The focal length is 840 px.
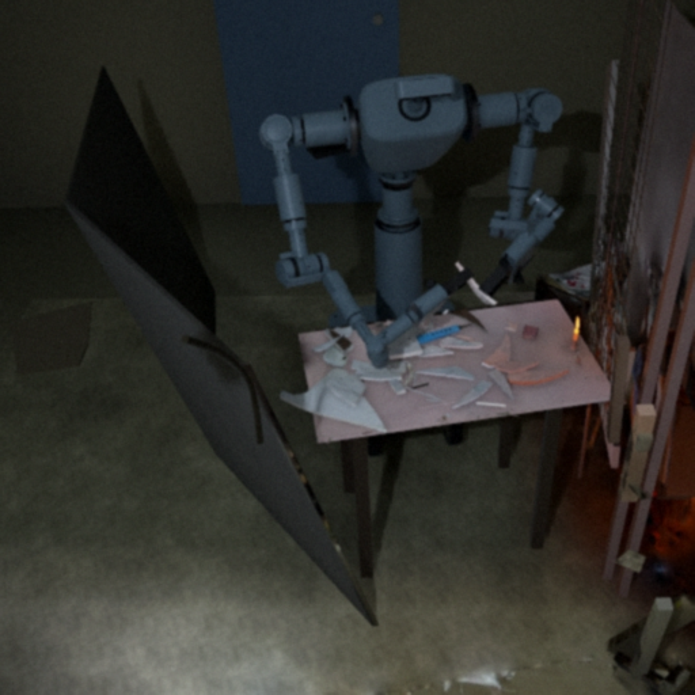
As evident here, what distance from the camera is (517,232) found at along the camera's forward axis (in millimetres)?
2621

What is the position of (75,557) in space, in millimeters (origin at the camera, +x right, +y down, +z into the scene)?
(-924, 712, 2866)

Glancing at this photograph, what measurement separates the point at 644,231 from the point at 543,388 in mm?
1391

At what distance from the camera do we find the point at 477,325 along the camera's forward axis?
2557 mm

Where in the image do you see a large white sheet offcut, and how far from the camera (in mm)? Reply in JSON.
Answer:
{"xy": [319, 405], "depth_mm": 2303}

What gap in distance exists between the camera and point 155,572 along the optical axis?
9.187ft

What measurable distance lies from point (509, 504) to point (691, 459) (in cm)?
75.3

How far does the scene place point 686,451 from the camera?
7.710 ft

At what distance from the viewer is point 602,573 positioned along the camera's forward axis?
8.818 ft

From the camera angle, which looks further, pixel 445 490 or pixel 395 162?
pixel 445 490

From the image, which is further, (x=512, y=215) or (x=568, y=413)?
(x=568, y=413)

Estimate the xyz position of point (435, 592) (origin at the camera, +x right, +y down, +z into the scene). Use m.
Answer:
(0.278, 0.778, 2.683)

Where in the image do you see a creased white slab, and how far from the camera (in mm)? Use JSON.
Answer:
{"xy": [353, 387], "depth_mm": 2336}

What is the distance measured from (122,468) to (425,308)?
1.58 metres

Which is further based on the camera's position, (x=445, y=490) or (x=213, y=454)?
(x=213, y=454)

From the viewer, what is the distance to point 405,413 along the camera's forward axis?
2275mm

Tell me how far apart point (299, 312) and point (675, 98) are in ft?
5.98

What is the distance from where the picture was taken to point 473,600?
2.65 meters

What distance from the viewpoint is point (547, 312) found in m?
2.60
